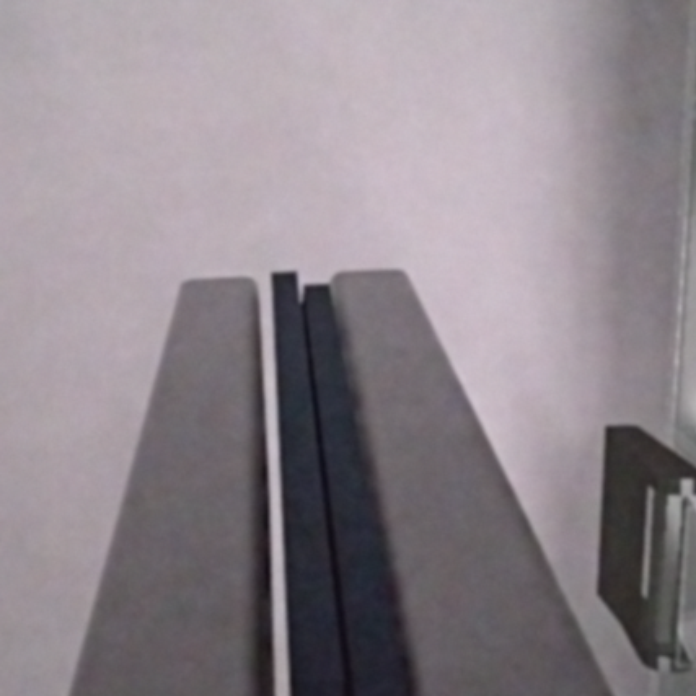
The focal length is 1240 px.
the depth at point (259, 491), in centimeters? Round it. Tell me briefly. Roughly 6 centimetres from the viewpoint.
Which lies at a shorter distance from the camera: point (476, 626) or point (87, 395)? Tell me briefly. The nearer one is point (476, 626).
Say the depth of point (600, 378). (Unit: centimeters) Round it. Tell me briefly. It's roughly 18 centimetres from the lens.
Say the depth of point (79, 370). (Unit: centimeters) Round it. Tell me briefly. Roughly 18 centimetres from the viewpoint.
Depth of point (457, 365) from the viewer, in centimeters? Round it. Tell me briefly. Close to 18 centimetres.
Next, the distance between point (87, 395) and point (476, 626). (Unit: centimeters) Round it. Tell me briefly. Somewhere around 14 centimetres.
